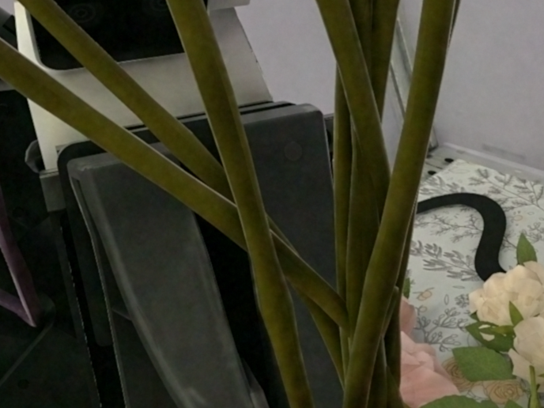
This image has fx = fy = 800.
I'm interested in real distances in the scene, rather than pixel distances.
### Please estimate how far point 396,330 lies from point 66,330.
201 mm

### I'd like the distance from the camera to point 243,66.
209 mm

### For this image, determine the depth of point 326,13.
71 mm

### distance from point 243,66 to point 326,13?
140 mm

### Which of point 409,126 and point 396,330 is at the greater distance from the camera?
point 396,330

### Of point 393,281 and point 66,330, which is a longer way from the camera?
point 66,330

